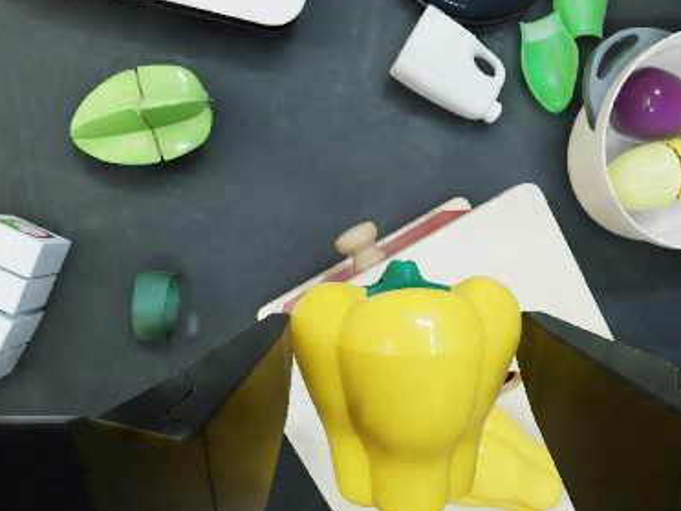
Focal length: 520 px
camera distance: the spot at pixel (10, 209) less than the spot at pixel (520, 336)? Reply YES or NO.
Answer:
NO.
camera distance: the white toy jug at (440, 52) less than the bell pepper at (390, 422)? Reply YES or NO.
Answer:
NO.
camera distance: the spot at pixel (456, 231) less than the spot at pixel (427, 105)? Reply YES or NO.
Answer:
YES.
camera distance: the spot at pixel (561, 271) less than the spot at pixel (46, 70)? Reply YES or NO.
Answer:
YES.
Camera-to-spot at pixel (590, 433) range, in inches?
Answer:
3.1 inches.
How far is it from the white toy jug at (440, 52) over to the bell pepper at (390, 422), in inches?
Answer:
10.1 inches.
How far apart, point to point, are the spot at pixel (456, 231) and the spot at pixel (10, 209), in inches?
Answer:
10.5 inches.
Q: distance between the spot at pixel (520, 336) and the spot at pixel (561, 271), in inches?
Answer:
5.5 inches.
